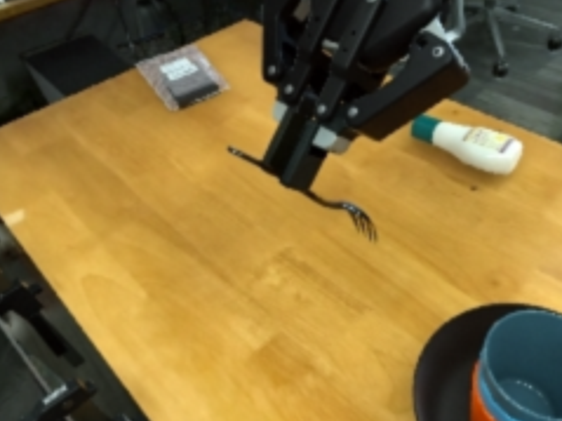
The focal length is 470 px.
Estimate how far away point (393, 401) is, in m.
0.41
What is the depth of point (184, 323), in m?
0.49
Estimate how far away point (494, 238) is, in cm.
53.5
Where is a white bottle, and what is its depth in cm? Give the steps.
Location: (480, 144)
Opposite edges: (432, 132), (517, 160)
Size in pixels = sqrt((517 - 432)**2 + (160 - 132)**2) = 89 px
Actual size ~ 11.7 cm
Distance from the camera = focal length * actual size / size in pixels = 470 * 11.7 / 89 = 61.8 cm
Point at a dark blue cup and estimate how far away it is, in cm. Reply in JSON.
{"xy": [556, 379], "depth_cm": 34.5}
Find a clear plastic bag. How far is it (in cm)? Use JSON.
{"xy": [193, 76], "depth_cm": 81.5}
